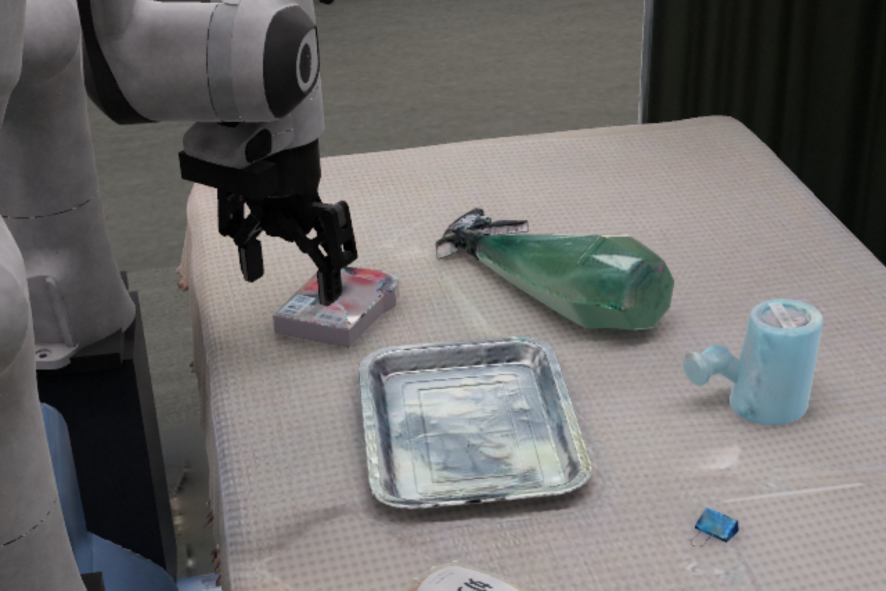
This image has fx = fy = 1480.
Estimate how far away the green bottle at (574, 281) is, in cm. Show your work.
Real size ≈ 8.8 cm
Opposite edges: (574, 233), (574, 322)
Apparent size = 322 − 233 = 89 px
Distance = focal length × real size ÷ apparent size = 1480 × 8.8 ÷ 89 = 146.3 cm
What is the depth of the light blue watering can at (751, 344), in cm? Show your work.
Real size ≈ 10.4 cm
Opposite edges: (739, 416), (759, 304)
Apparent size = √((759 − 739)² + (416 − 304)²) = 114 px
Distance = focal length × real size ÷ apparent size = 1480 × 10.4 ÷ 114 = 135.0 cm
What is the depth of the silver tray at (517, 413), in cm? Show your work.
Real size ≈ 18.6 cm
Opposite edges: (364, 431), (574, 411)
Apparent size = √((574 − 364)² + (431 − 411)²) = 211 px
Distance = focal length × real size ÷ apparent size = 1480 × 18.6 ÷ 211 = 130.5 cm
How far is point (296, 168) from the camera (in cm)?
131.7
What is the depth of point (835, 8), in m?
2.092
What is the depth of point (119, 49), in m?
1.158
